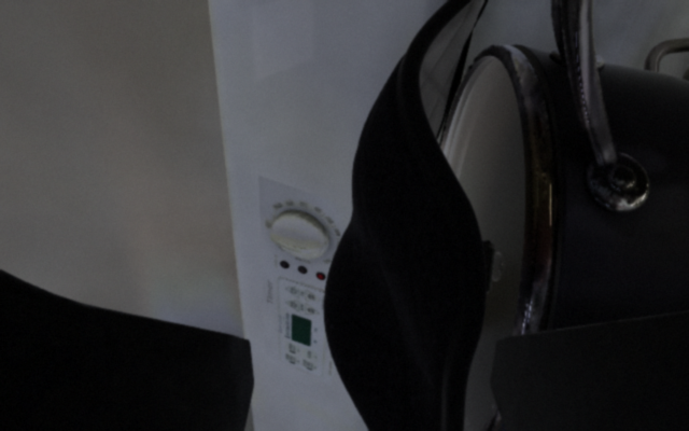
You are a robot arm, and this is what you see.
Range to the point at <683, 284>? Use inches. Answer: ~5.5 in.
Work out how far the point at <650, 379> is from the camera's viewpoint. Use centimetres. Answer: ~5.2 cm.
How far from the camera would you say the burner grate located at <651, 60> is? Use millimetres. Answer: ~245 mm.
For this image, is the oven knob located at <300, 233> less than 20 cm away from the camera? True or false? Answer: False.
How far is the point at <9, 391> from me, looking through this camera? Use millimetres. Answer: ~31 mm.
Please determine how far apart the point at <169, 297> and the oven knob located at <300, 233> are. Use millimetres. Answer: ~550 mm.
